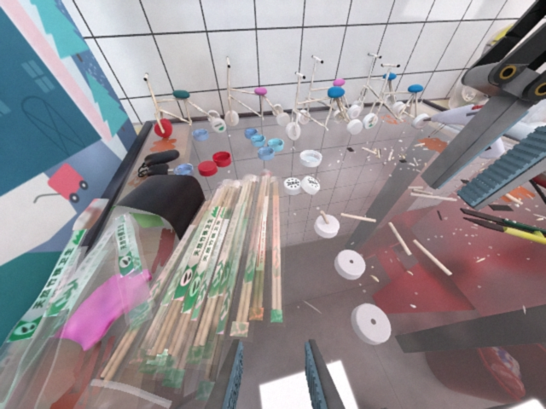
1. Is the wrapped chopsticks near x=207, y=271 or the white bottle cap near x=363, y=317 the nearer one?
[A] the wrapped chopsticks
[B] the white bottle cap
B
2. Is point x=522, y=24 or point x=27, y=239 the nearer one?
[A] point x=27, y=239
[B] point x=522, y=24
B
3. Is point x=17, y=111 or point x=258, y=151 the nearer one?
[A] point x=258, y=151
[B] point x=17, y=111
B
4. Is point x=206, y=162 or point x=541, y=61 the nearer one?
[A] point x=206, y=162
[B] point x=541, y=61
B
5. Depth reading at point x=8, y=64?
[A] 110 millimeters
[B] 65 millimeters
[C] 312 millimeters
[D] 185 millimeters
D
6. Estimate how far the wrapped chopsticks near x=207, y=271 lies from point x=27, y=239 in the physical scene.
[A] 176 millimeters
[B] 82 millimeters
A
7. What is the true 3D distance from point x=17, y=111 to point x=8, y=64?
[A] 48 millimeters
[B] 80 millimeters
A
8. In three-dimensional space, how far apart are point x=541, y=61 and the white bottle cap near x=363, y=317?
[A] 211 millimeters
[B] 108 millimeters
A
